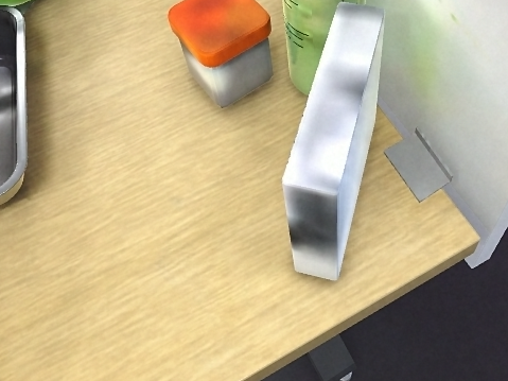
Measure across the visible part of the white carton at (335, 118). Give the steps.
Physical size: about 20.3 cm
Endpoints: (300, 272), (362, 5)
Size in pixels = sqrt((362 - 300)^2 + (272 - 5)^2) = 274 px
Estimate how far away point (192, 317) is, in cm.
46.2
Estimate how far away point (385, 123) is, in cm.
55.6
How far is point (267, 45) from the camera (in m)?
0.547
